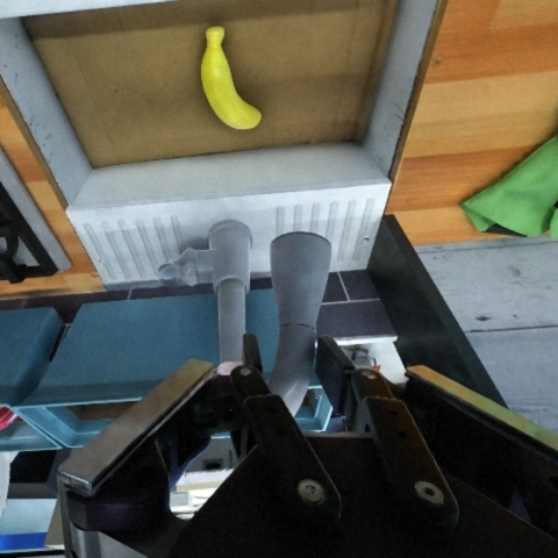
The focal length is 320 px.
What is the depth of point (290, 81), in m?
0.327
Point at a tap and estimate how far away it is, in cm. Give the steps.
Position in the image: (293, 278)
Edges: (298, 410), (301, 231)
Apparent size = √((301 - 298)² + (410 - 231)²) = 179 px
True size ≈ 9.6 cm
Distance = focal length × true size / apparent size = 320 × 9.6 / 179 = 17.2 cm
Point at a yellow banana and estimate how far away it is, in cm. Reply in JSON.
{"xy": [223, 99], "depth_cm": 30.2}
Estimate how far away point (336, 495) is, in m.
0.067
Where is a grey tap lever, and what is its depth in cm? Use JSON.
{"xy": [165, 272], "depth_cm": 25.7}
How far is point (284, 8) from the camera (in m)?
0.277
